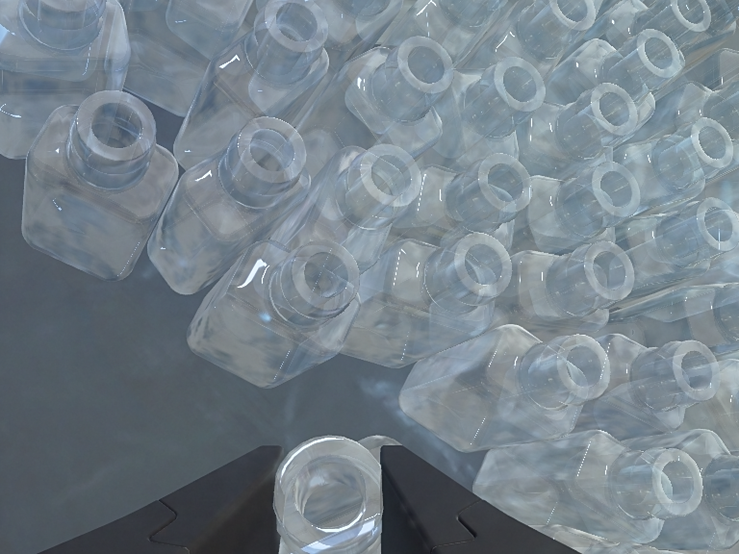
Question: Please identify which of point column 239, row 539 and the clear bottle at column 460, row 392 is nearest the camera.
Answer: point column 239, row 539

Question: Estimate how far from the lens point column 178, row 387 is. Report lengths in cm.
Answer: 26

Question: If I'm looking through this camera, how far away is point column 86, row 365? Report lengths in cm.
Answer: 25

